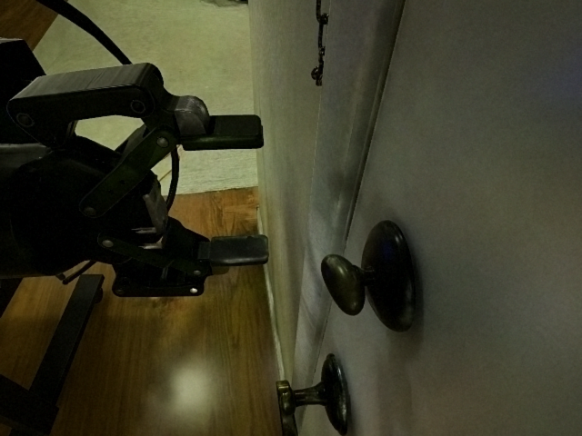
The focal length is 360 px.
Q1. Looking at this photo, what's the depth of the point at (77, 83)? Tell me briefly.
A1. The point at (77, 83) sits about 150 millimeters away.

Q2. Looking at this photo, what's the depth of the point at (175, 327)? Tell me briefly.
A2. The point at (175, 327) sits about 1325 millimeters away.

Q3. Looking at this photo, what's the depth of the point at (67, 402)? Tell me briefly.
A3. The point at (67, 402) sits about 1146 millimeters away.

